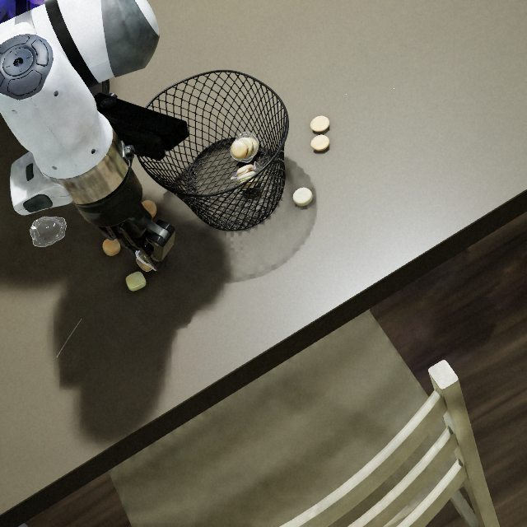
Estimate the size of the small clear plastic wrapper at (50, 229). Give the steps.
Actual size ≈ 4.9 cm
Edges: (30, 235), (65, 225)
Size in the image = √((65 - 30)² + (235 - 225)²) = 36 px
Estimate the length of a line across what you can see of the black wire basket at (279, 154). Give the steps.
Actual size ≈ 18.8 cm
Edges: (202, 220), (227, 70)
Size in the image = √((227 - 202)² + (220 - 70)²) = 152 px
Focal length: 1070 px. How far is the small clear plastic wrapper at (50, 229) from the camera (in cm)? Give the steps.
Distance from the camera = focal length × actual size / size in the image = 1070 × 4.9 / 36 = 145.6 cm
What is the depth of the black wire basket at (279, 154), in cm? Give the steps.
Distance from the camera = focal length × actual size / size in the image = 1070 × 18.8 / 152 = 132.3 cm
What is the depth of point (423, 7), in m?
1.42
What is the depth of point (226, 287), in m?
1.27
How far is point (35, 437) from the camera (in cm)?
123.3
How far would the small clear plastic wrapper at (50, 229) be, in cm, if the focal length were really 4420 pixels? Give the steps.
Distance from the camera = focal length × actual size / size in the image = 4420 × 4.9 / 36 = 601.6 cm
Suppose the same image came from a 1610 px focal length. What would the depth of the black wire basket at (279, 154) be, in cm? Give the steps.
Distance from the camera = focal length × actual size / size in the image = 1610 × 18.8 / 152 = 199.1 cm
